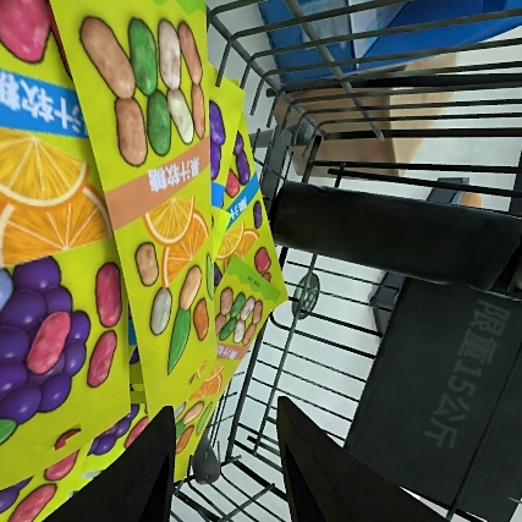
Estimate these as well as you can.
Q: Is the arm lined up on point (122, 415), give or take 40 millimeters? Answer yes or no.
A: No.
Q: For pointing straight at the black cylinder seen at (439, 229), is the needed shift up or down in the camera frame?
A: up
Q: How far forward is the black cylinder seen at (439, 229), measured from the fingertips along where the gripper points in mm? Digits only.
A: 180
Q: Estimate the vertical offset, in the gripper frame, from the end-effector axis to point (120, 16). Report lengths in mm. Digits only. Positive means down.
A: -127
Q: Relative to the hand, does the black cylinder seen at (439, 229) fall on the left or right?
A: right
Q: What's the camera's distance to the grey wire shopping cart seen at (485, 377) in mm? Digits only.
A: 305
Q: How much left-right adjustment before the fingers are lined up with the grey wire shopping cart seen at (485, 377) in mm? Digits only. Use signs: + is left.
A: -249
